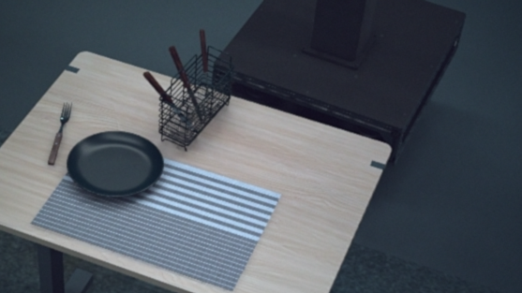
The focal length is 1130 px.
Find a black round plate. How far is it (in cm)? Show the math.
Position in the image: (109, 158)
Edges: (66, 164), (163, 164)
Apparent size = 163 - 66 = 97 px
Actual size ~ 21.1 cm
Depth = focal length * actual size / apparent size = 1130 * 21.1 / 97 = 245.8 cm
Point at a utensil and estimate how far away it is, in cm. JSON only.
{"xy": [206, 64], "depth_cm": 258.1}
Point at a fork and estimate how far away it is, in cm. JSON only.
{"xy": [55, 150], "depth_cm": 250.7}
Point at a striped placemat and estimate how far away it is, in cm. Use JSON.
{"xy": [217, 243], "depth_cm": 234.7}
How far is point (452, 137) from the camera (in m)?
3.656
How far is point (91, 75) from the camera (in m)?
2.721
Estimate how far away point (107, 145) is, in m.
2.528
